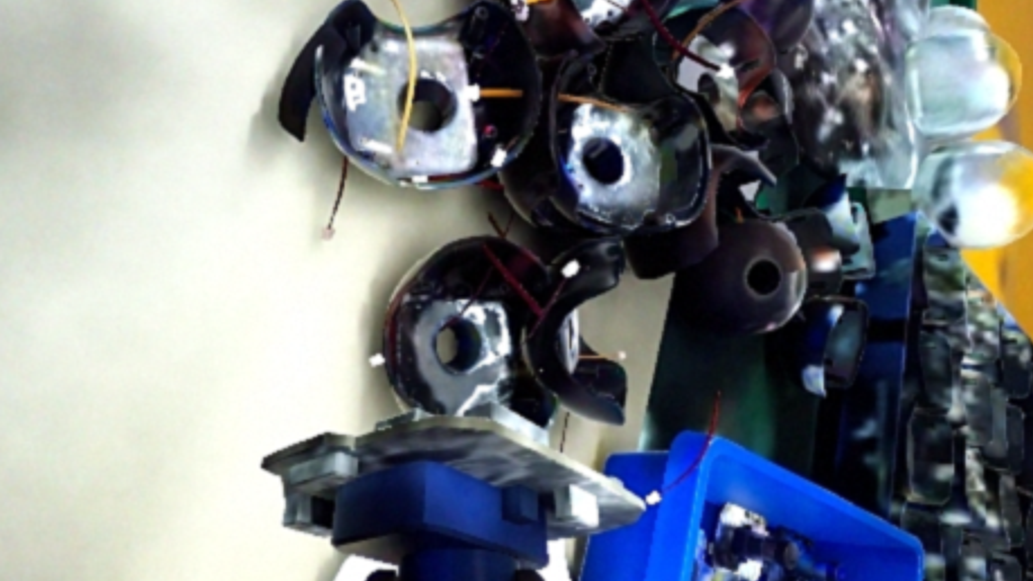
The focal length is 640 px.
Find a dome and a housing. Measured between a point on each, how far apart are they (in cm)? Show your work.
Dome: at (964, 77), depth ≈ 50.7 cm
Housing: at (719, 280), depth ≈ 38.5 cm
Gap in the image plane ≈ 29.2 cm
Depth gap = 50.7 - 38.5 = 12.2 cm
Distance = √(gap in the image plane² + depth gap²) = √(29.2² + 12.2²) = 31.6 cm
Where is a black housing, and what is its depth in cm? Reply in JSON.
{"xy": [439, 59], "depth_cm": 26.5}
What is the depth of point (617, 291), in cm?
35.7
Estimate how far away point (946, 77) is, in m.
0.513
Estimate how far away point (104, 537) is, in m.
0.205
